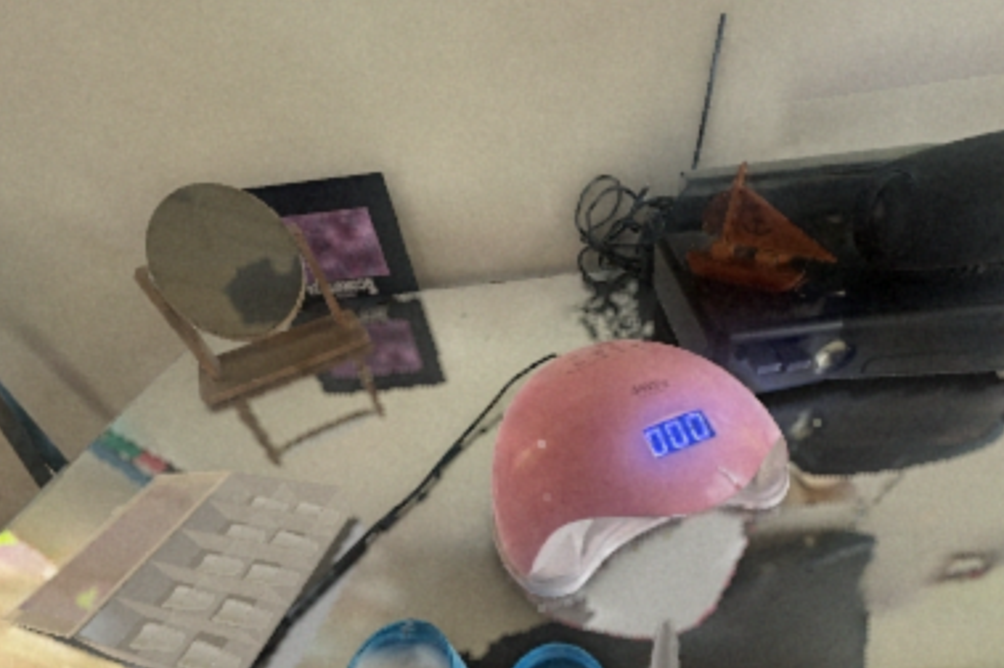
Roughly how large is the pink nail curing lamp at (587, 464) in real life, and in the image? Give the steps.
Actual size ~ 18.5 cm
Edge pixels: (490, 506), (752, 394)
Size in pixels = sqrt((752 - 490)**2 + (506 - 394)**2) = 285 px
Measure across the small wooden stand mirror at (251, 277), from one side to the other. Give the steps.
Actual size ~ 16.0 cm
Edge pixels: (169, 323), (308, 246)
Size in pixels = sqrt((308 - 169)**2 + (323 - 246)**2) = 159 px
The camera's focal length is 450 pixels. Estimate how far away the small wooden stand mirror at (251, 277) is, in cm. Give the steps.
Distance from the camera = focal length * actual size / size in pixels = 450 * 16.0 / 159 = 45.3 cm
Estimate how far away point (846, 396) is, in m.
0.40
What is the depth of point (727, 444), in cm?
25.7
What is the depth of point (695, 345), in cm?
40.6
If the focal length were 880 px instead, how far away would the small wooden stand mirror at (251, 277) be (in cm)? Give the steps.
Distance from the camera = focal length * actual size / size in pixels = 880 * 16.0 / 159 = 88.6 cm
